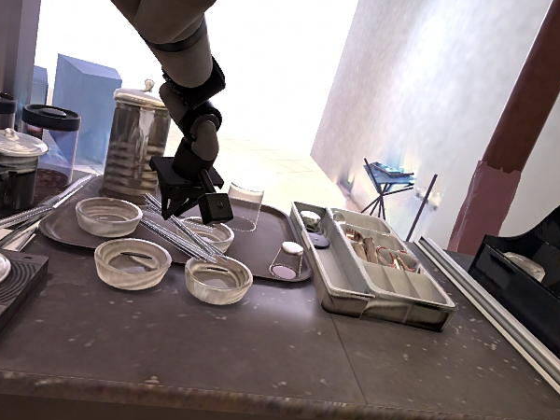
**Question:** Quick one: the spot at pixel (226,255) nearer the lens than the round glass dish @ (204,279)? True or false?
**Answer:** false

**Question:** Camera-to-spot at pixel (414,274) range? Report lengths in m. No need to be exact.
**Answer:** 0.77 metres

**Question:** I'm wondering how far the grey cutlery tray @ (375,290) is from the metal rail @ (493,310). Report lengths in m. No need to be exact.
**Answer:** 0.32 metres

